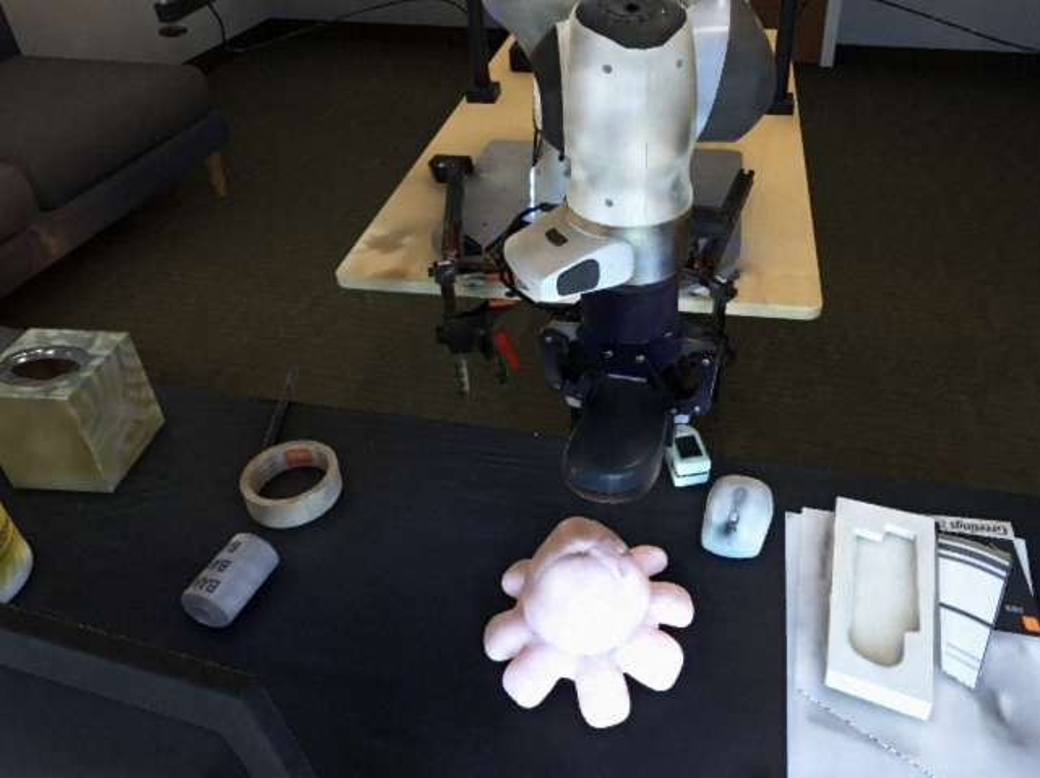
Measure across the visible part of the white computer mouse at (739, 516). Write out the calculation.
Actual size ~ 6.2 cm
Edge pixels: (705, 510), (770, 523)
Apparent size = sqrt((770 - 705)**2 + (523 - 510)**2) = 66 px
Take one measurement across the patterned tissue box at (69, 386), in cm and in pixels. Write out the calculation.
Actual size ~ 16.5 cm
Edge pixels: (65, 489), (72, 330)
Apparent size = sqrt((72 - 65)**2 + (489 - 330)**2) = 159 px
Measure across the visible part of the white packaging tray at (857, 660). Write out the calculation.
Actual size ~ 8.5 cm
Edge pixels: (829, 605), (932, 611)
Apparent size = sqrt((932 - 829)**2 + (611 - 605)**2) = 103 px
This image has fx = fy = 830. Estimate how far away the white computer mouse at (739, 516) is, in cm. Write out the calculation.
Depth = focal length * actual size / apparent size = 830 * 6.2 / 66 = 78.0 cm
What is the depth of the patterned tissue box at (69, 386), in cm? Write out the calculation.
Depth = focal length * actual size / apparent size = 830 * 16.5 / 159 = 86.1 cm
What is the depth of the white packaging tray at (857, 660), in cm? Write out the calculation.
Depth = focal length * actual size / apparent size = 830 * 8.5 / 103 = 68.5 cm
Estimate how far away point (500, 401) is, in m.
2.08
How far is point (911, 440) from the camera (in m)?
1.94
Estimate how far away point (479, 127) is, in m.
1.61
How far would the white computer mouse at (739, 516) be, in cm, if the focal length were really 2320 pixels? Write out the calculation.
Depth = focal length * actual size / apparent size = 2320 * 6.2 / 66 = 217.9 cm
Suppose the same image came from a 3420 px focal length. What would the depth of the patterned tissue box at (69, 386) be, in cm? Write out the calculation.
Depth = focal length * actual size / apparent size = 3420 * 16.5 / 159 = 354.9 cm
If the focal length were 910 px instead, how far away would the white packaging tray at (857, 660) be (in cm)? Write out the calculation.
Depth = focal length * actual size / apparent size = 910 * 8.5 / 103 = 75.1 cm
